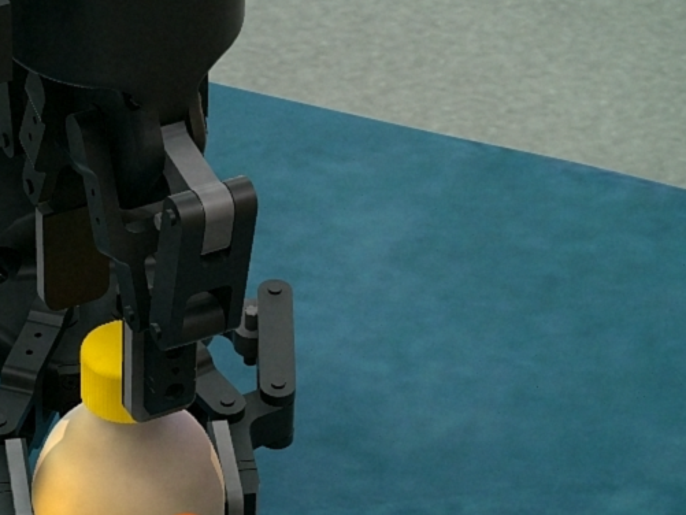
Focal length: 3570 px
- the surface at (106, 241) range from camera: 104.2 cm
- distance from camera to the surface at (73, 102): 105.2 cm
- distance camera to the surface at (6, 282): 121.9 cm
